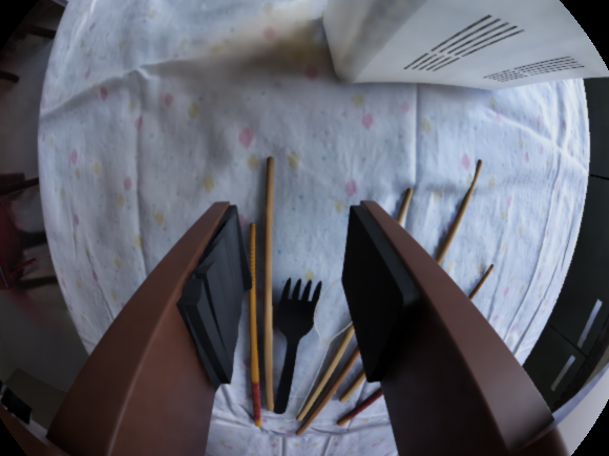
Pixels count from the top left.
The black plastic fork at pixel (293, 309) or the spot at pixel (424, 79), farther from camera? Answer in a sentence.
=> The black plastic fork at pixel (293, 309) is farther.
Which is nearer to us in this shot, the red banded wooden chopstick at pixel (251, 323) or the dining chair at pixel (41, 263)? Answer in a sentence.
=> The red banded wooden chopstick is in front.
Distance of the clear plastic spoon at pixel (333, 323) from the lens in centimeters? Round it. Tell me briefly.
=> Close to 17 centimetres.
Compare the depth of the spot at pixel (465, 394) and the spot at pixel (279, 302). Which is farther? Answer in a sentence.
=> It's the spot at pixel (279, 302).
